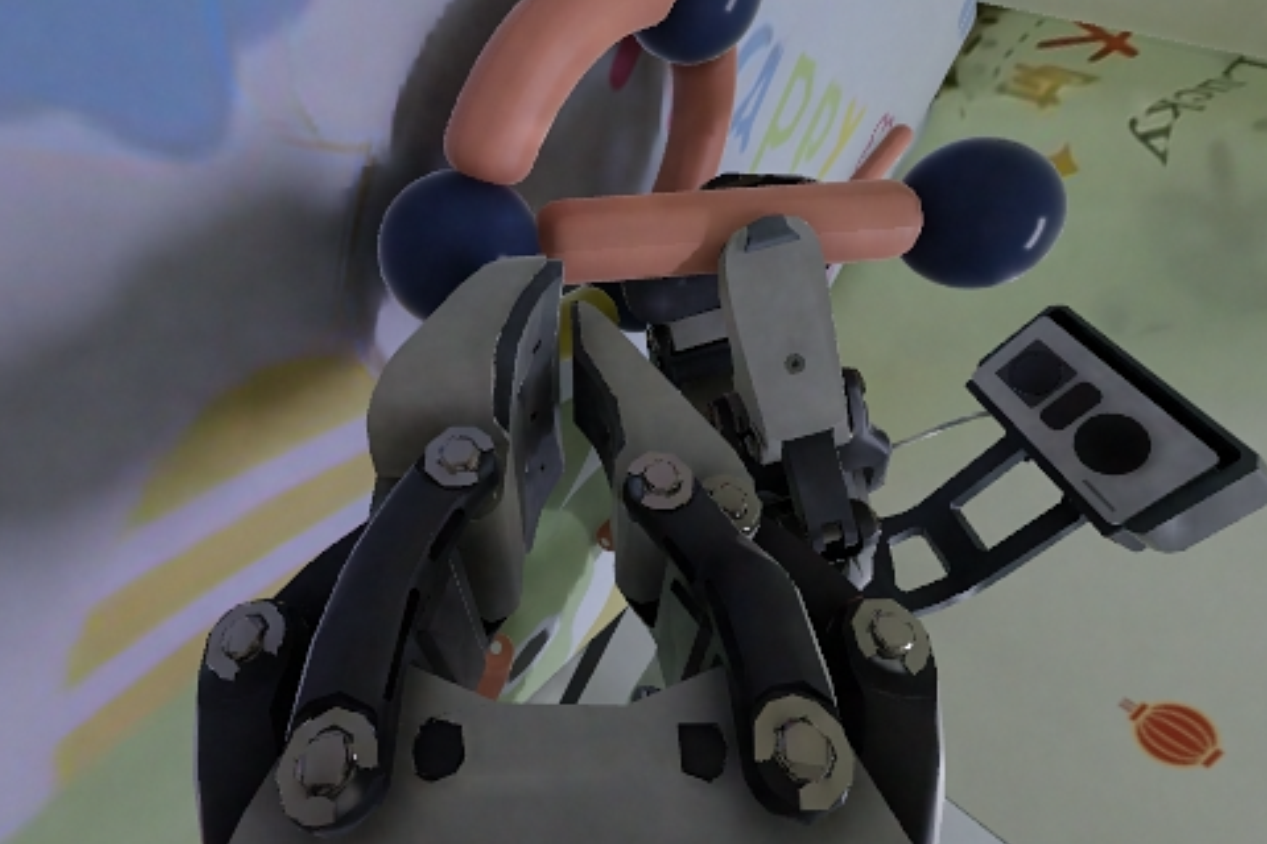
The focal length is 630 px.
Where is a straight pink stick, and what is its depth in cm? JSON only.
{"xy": [653, 228], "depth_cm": 13.3}
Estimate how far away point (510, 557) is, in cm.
9.3
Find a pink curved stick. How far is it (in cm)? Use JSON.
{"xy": [571, 1], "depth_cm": 12.2}
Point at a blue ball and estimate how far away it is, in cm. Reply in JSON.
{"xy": [993, 220], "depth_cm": 13.2}
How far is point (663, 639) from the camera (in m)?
0.090
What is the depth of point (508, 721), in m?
0.064
